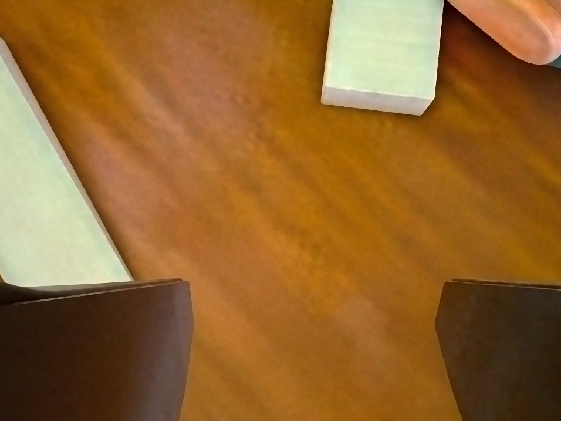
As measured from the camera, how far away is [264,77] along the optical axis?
0.181 m

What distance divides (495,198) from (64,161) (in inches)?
4.69

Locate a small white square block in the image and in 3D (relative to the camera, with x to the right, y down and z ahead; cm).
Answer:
(375, 36), at (2.5, -4.6, 16.8)

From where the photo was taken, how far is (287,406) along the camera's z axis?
0.168m

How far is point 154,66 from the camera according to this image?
0.181 m

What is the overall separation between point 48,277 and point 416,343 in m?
0.101

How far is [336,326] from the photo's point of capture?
17.1cm

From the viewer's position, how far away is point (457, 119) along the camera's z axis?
18.0cm

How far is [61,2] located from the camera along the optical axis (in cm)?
18.4

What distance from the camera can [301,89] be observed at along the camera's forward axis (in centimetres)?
18.1

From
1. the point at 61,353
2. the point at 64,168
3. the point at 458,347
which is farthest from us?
the point at 64,168

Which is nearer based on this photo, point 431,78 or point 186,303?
point 186,303

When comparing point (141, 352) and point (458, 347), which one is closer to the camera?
point (141, 352)

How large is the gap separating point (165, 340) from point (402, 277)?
9.8 cm

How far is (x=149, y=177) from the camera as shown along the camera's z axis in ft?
0.579

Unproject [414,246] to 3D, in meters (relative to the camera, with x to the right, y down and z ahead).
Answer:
(0.037, 0.010, 0.175)

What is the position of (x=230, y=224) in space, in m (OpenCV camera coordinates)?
(-0.014, 0.004, 0.175)

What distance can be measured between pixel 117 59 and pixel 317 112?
59mm
